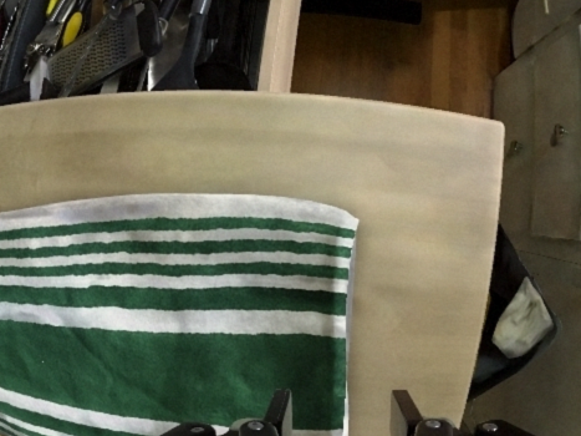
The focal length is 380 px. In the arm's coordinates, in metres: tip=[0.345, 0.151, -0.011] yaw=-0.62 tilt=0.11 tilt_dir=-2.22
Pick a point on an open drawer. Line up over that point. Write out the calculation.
Open drawer: at (284, 39)
Going straight down, the gripper lands at: (339, 383)
Gap right in the image ≈ -0.045 m
Gap up in the image ≈ 0.240 m
Image right, in the arm's axes = (cos(yaw), sin(yaw)) = (cos(-0.62), sin(-0.62)) = (0.814, -0.581)
Image up, in the arm's axes = (-sin(yaw), cos(yaw)) = (0.581, 0.814)
Move = gap right * image right + gap up * image up = -0.045 * (0.814, -0.581) + 0.240 * (0.581, 0.814) = (0.103, 0.222) m
Goal = tip + move = (0.345, 0.151) + (0.103, 0.222) = (0.448, 0.373) m
Length of the move = sqrt(0.103^2 + 0.222^2) = 0.245 m
Lined up before the move (within 0.02 m)? 0.245 >= 0.02, so no
